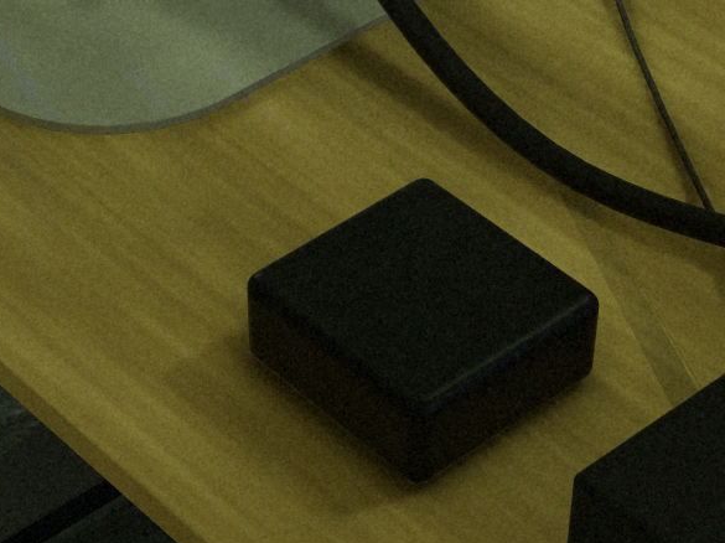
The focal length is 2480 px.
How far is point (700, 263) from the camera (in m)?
1.20
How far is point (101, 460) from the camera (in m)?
1.13
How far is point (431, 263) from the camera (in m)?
1.13
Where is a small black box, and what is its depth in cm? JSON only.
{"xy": [472, 319], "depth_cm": 110.2}
